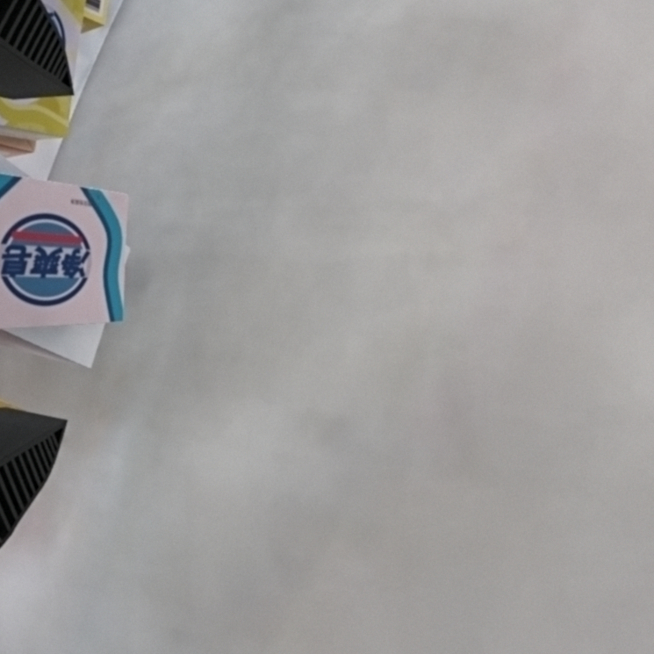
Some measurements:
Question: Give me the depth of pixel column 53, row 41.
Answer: 12.3 cm

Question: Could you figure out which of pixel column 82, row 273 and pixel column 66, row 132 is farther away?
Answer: pixel column 66, row 132

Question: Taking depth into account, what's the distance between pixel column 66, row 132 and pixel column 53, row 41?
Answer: 16.4 cm

